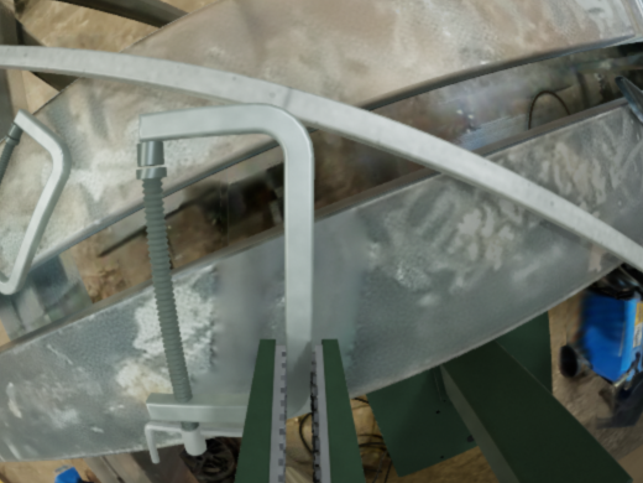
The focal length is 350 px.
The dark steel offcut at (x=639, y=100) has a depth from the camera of 14.9 cm.
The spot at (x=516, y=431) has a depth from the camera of 47.4 cm.
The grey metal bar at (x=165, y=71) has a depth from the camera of 13.3 cm.
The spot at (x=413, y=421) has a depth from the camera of 84.6 cm.
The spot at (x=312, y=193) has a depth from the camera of 9.9 cm.
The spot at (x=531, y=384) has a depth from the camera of 55.8 cm.
